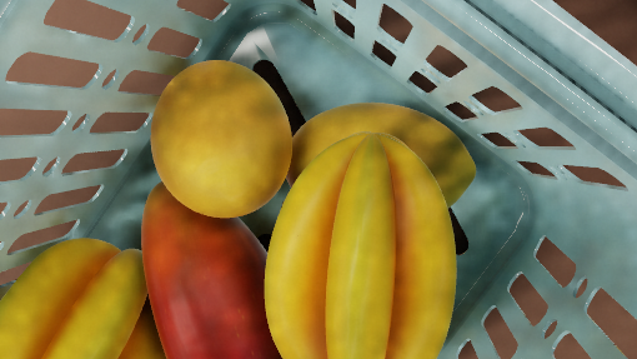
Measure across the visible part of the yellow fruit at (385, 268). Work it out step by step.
Real size ≈ 6.9 cm
Edge pixels: (266, 268), (456, 268)
Size in the image = 456 - 266 = 190 px
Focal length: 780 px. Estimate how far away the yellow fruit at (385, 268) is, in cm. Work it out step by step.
Depth = focal length × real size / size in the image = 780 × 6.9 / 190 = 28.3 cm
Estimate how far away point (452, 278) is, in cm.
28.4
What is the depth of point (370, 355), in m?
0.274
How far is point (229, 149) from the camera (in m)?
0.292
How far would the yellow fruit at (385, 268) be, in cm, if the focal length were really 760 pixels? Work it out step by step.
Depth = focal length × real size / size in the image = 760 × 6.9 / 190 = 27.6 cm
